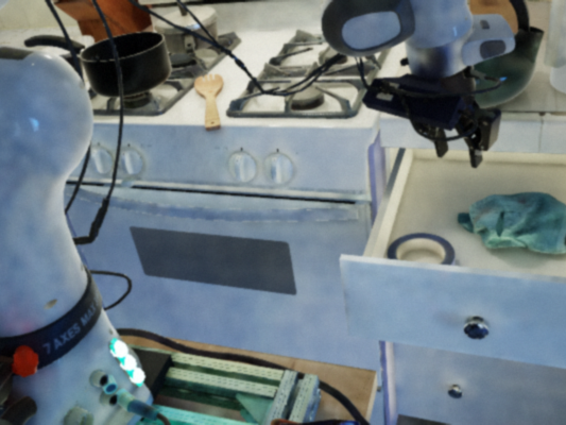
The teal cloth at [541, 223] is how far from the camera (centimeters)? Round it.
96cm
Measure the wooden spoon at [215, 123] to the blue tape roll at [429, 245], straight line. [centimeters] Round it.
45cm
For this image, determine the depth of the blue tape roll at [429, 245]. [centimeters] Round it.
99cm
